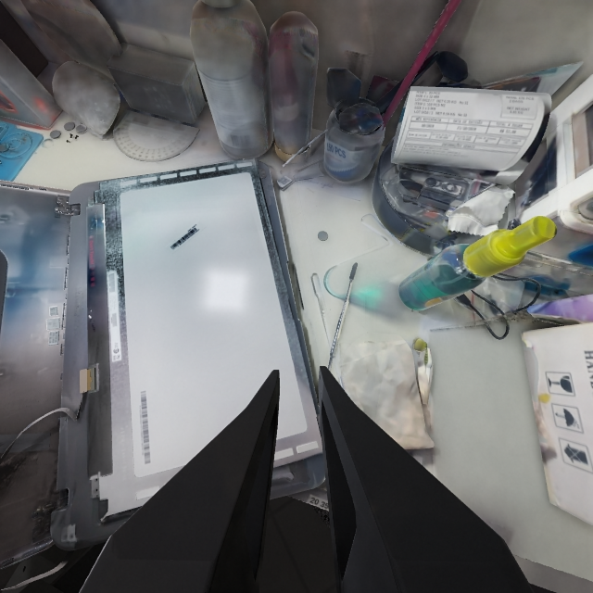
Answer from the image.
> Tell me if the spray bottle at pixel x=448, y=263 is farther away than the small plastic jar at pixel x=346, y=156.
nope
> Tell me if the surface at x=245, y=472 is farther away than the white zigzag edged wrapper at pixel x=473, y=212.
nope
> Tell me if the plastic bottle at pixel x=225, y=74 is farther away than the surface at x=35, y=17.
nope
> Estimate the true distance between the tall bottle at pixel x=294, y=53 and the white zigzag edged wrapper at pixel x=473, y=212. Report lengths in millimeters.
Around 238mm, point to point.
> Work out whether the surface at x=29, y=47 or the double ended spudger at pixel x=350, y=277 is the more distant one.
It would be the surface at x=29, y=47.
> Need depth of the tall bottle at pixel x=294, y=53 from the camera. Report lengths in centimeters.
21.7cm from the camera.
